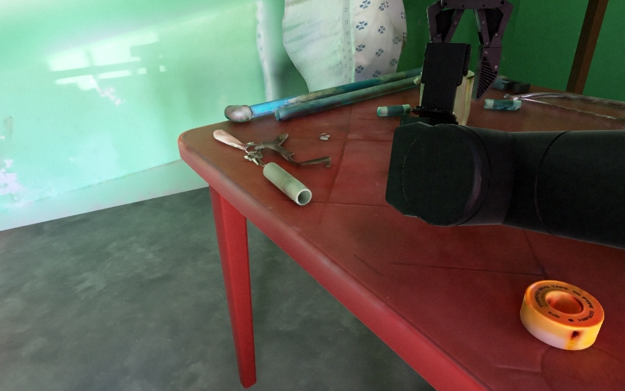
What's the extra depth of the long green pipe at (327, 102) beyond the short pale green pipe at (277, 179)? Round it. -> The gap is 34 centimeters.
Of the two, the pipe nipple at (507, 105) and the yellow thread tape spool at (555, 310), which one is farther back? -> The pipe nipple, it's more distant.
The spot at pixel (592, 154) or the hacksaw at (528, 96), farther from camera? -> My answer is the hacksaw at (528, 96).
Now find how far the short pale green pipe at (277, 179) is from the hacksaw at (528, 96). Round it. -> 70 centimeters or so.
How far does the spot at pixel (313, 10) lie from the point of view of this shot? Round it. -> Roughly 137 centimeters from the viewpoint.
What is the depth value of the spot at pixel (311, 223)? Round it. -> That's 52 centimeters.
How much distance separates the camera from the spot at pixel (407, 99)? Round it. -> It's about 100 centimeters away.
